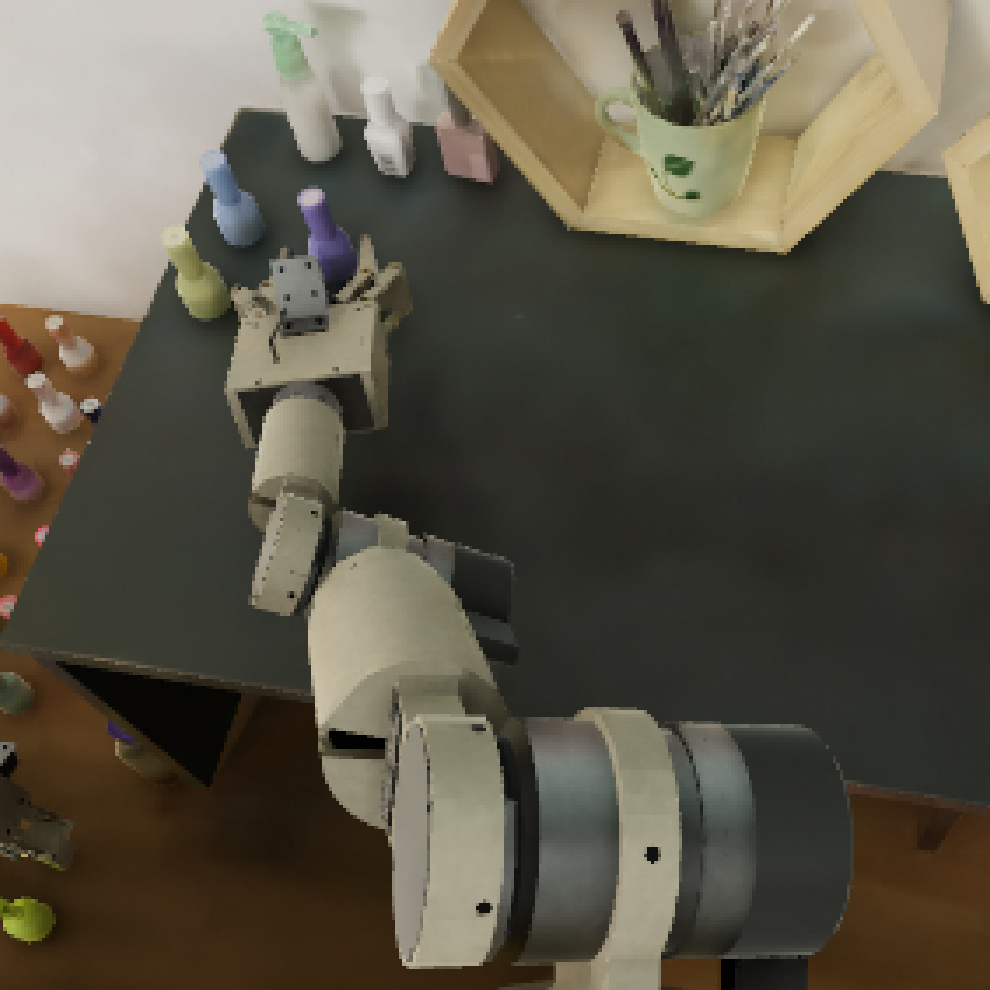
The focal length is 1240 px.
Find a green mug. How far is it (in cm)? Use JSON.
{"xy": [711, 183], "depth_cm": 82.0}
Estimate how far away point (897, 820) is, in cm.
98.9
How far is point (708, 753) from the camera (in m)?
0.395
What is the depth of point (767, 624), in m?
0.737
